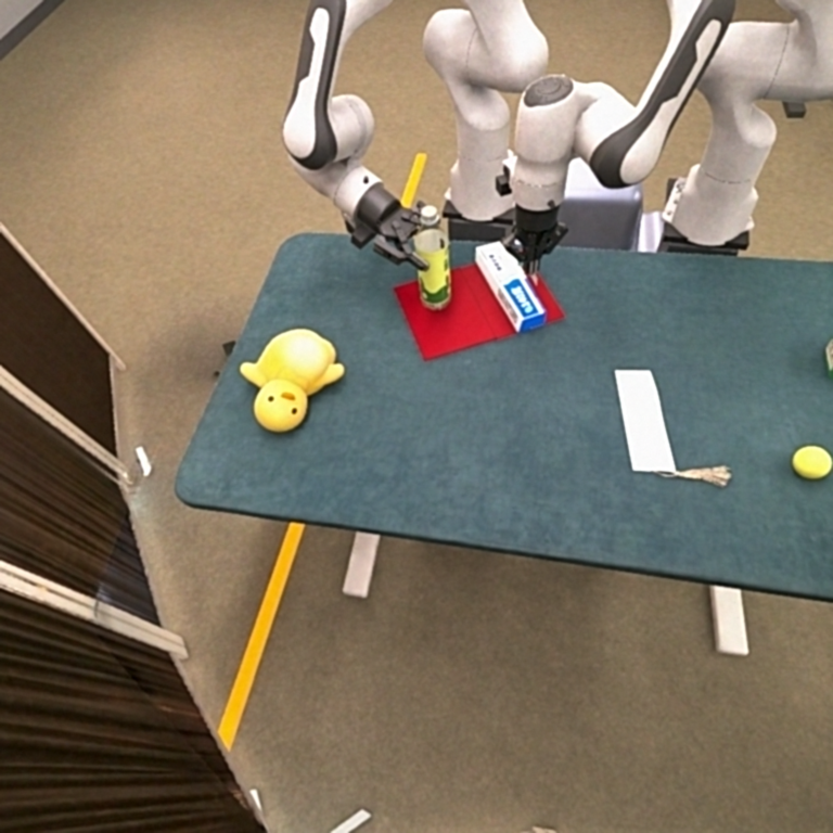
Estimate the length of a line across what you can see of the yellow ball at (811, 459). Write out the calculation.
Real span ≈ 5.0 cm
Opposite edges: (811, 446), (811, 478)
Span in pixels = 478 − 446 = 32 px
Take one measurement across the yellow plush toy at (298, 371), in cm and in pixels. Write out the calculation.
Real span ≈ 18.8 cm
Opposite edges: (255, 407), (330, 345)
Span in pixels = √((330 − 255)² + (407 − 345)²) = 97 px
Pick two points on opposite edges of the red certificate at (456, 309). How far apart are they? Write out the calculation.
Real span ≈ 19.4 cm
Opposite edges: (409, 324), (496, 297)
Span in pixels = √((496 − 409)² + (324 − 297)²) = 91 px
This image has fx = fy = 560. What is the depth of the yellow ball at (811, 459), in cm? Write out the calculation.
Distance from the camera = focal length × real span ÷ span in pixels = 560 × 5.0 ÷ 32 = 87.5 cm
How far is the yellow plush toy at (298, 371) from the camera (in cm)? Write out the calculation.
Distance from the camera = focal length × real span ÷ span in pixels = 560 × 18.8 ÷ 97 = 108.5 cm
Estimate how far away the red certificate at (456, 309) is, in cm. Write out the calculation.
Distance from the camera = focal length × real span ÷ span in pixels = 560 × 19.4 ÷ 91 = 119.4 cm
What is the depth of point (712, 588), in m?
1.509
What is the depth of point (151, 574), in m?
1.614
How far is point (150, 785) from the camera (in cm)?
96.4
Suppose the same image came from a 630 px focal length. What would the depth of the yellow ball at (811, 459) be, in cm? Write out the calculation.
Distance from the camera = focal length × real span ÷ span in pixels = 630 × 5.0 ÷ 32 = 98.4 cm
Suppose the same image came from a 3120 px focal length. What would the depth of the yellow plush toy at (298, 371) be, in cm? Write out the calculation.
Distance from the camera = focal length × real span ÷ span in pixels = 3120 × 18.8 ÷ 97 = 604.7 cm
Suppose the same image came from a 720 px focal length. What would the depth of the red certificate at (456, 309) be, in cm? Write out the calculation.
Distance from the camera = focal length × real span ÷ span in pixels = 720 × 19.4 ÷ 91 = 153.5 cm
